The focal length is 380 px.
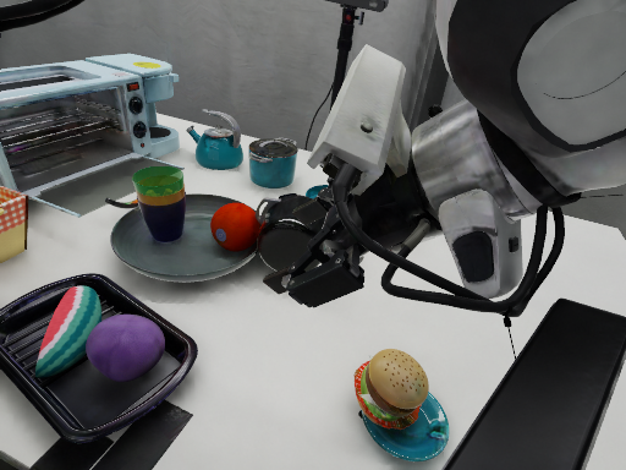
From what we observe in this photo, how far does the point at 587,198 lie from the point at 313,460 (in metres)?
1.36

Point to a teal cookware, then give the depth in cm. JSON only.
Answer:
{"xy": [207, 146], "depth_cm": 90.9}

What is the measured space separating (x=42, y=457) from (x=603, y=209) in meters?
1.61

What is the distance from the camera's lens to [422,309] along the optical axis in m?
0.59

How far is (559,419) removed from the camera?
13.4cm

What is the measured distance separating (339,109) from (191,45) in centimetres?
156.7

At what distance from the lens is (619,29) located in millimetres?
128

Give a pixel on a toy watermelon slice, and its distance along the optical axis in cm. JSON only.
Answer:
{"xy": [72, 313], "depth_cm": 45.2}

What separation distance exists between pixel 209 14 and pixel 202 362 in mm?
1416

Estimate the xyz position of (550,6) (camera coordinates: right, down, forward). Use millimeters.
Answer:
(79, -76, 125)

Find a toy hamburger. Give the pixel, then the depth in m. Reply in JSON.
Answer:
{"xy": [379, 398], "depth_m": 0.392}

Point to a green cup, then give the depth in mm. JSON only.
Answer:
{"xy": [143, 182], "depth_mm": 632}

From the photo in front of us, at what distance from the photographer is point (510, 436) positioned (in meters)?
0.13

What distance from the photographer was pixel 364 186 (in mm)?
206

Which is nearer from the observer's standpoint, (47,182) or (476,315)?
(476,315)

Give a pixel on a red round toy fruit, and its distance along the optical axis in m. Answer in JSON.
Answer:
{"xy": [230, 229], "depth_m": 0.619}

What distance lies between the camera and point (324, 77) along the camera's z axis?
4.689ft

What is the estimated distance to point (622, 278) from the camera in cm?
72.2

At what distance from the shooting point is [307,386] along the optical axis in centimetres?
45.6

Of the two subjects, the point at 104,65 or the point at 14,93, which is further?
the point at 104,65

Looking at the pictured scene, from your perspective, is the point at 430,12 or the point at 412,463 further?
the point at 430,12

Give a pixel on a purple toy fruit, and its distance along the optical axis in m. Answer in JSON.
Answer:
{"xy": [139, 342], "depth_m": 0.414}

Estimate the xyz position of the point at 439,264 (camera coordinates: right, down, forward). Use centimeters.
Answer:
(23.3, 5.5, 69.5)
